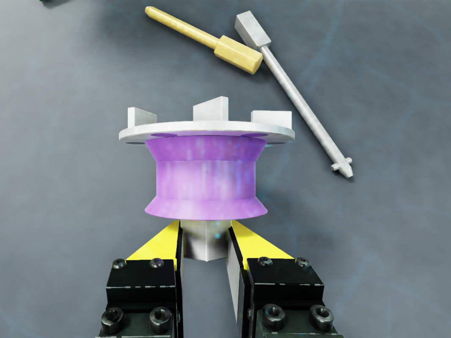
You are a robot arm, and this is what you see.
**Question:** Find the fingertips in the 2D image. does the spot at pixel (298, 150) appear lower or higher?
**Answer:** higher

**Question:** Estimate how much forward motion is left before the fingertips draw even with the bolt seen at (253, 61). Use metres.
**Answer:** about 0.087 m

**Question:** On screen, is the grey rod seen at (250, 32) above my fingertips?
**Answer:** yes

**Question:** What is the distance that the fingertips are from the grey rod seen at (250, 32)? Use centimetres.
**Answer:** about 15.6 cm

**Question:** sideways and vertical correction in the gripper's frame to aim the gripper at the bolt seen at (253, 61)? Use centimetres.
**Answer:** right: 3.7 cm, up: 8.6 cm

